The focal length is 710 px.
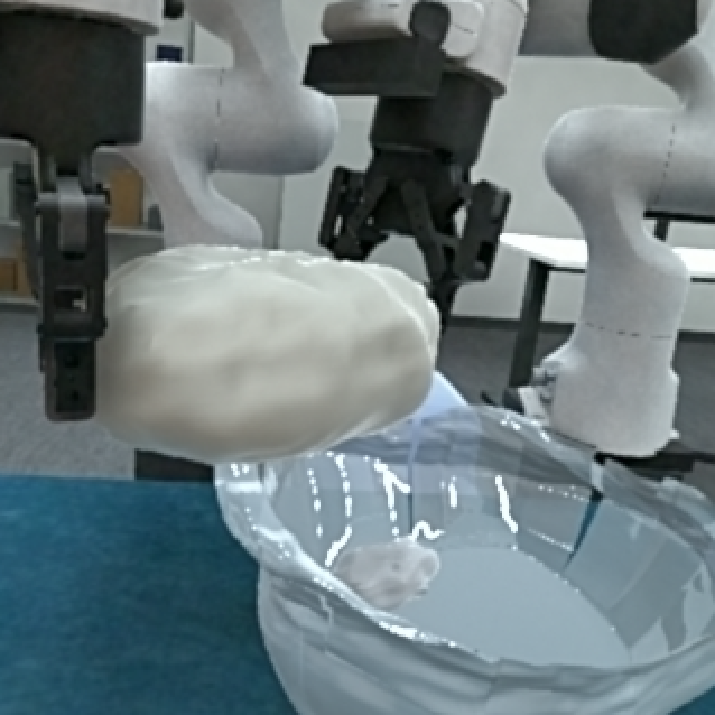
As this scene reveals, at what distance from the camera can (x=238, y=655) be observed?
1.546ft

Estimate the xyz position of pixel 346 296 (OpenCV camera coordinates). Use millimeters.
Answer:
(-7, -30, 347)

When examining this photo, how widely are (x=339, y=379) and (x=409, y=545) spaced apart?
267mm

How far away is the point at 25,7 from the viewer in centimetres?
26.0

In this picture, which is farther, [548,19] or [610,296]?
[610,296]

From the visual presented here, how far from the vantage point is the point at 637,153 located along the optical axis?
2.605 feet

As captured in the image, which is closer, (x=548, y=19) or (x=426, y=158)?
(x=426, y=158)

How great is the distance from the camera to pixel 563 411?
88.9 centimetres

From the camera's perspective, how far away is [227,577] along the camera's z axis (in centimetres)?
55.3

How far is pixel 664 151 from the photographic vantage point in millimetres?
787

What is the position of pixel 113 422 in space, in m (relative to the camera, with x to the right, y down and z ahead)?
(-0.116, 0.030, 0.325)

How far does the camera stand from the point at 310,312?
1.066 feet

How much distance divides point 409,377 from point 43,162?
0.204 m

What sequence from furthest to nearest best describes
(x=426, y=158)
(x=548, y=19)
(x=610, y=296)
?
1. (x=610, y=296)
2. (x=548, y=19)
3. (x=426, y=158)

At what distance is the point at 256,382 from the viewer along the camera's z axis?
31.0 centimetres

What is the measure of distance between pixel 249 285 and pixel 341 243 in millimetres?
201

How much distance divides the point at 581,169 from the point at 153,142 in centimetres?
47.0

